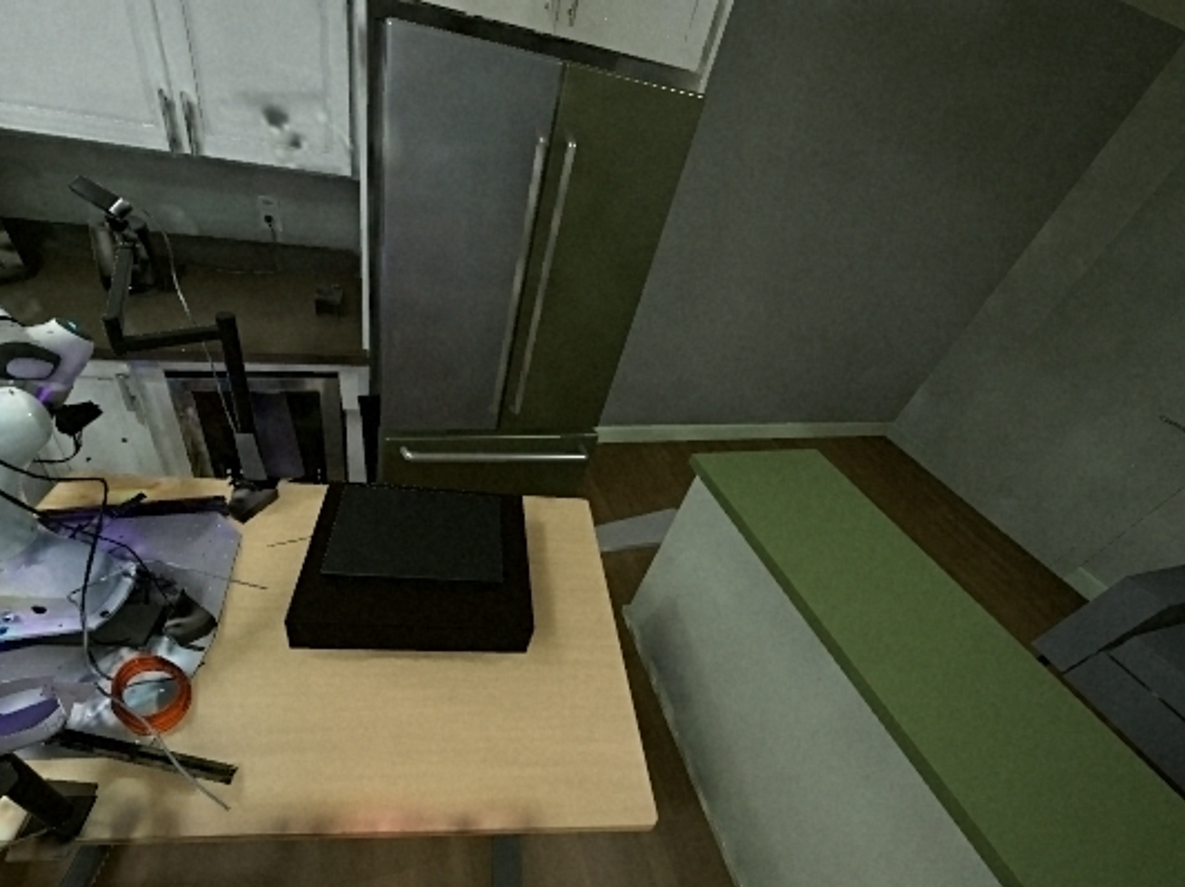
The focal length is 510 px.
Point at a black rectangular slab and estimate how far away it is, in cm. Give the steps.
Pixel: (403, 527)
Endpoints: (331, 531), (500, 539)
Size in the image = √((500 − 331)² + (539 − 531)²) = 169 px
True size ≈ 34.0 cm
Depth = focal length × true size / size in the image = 510 × 34.0 / 169 = 102.6 cm
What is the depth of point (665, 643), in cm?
185.8
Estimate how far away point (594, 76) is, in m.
1.27
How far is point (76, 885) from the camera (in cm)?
118.6
